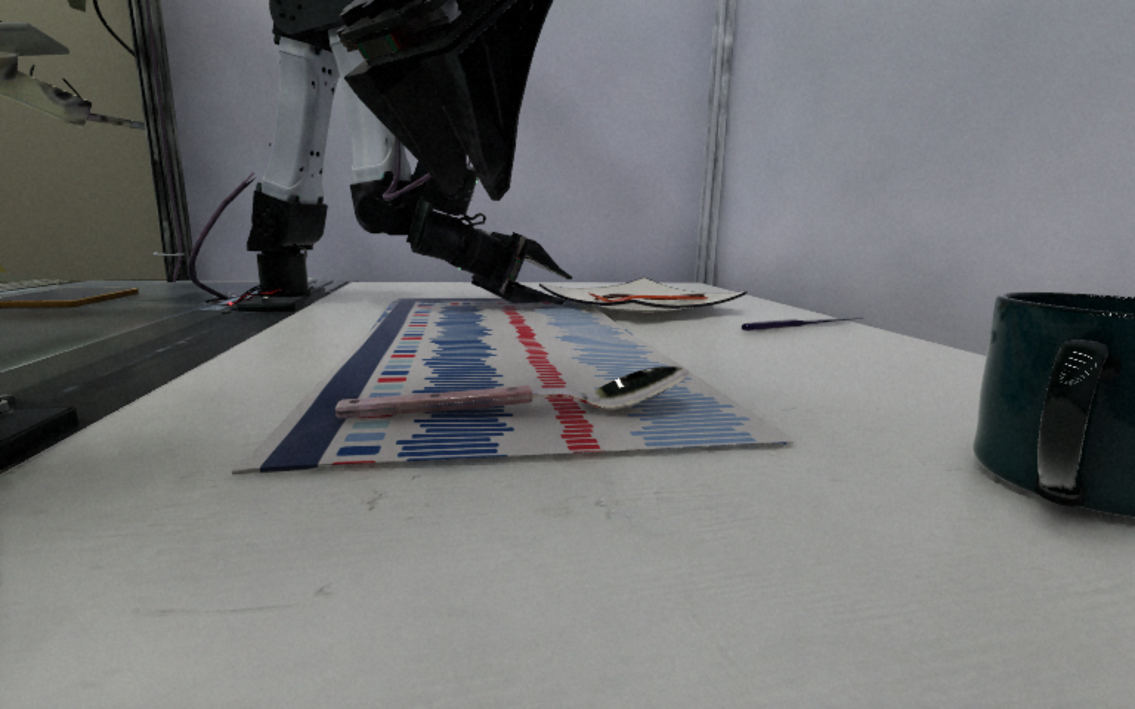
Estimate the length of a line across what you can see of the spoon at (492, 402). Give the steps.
Actual span ≈ 20.3 cm
Edge pixels: (341, 418), (678, 383)
Span in the image = √((678 − 341)² + (418 − 383)²) = 339 px
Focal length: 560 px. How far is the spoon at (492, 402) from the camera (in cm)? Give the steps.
Distance = focal length × actual span / span in the image = 560 × 20.3 / 339 = 33.5 cm
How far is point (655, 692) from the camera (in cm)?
14.1
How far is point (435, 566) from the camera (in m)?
0.19
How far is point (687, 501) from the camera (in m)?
0.24
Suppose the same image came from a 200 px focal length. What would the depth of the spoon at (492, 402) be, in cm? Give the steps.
Distance = focal length × actual span / span in the image = 200 × 20.3 / 339 = 12.0 cm
